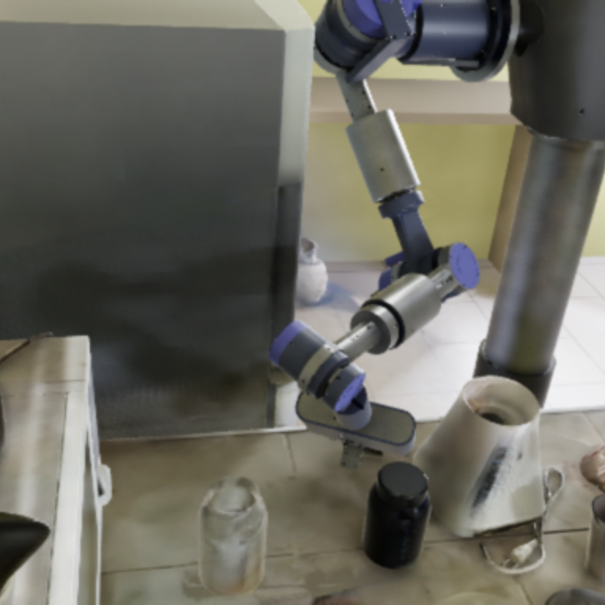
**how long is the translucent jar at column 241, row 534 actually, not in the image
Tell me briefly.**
around 5.8 inches

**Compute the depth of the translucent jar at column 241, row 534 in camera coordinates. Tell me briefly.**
Somewhere near 34.8 inches.

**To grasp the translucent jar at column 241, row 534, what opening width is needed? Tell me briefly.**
My estimate is 3.2 inches.

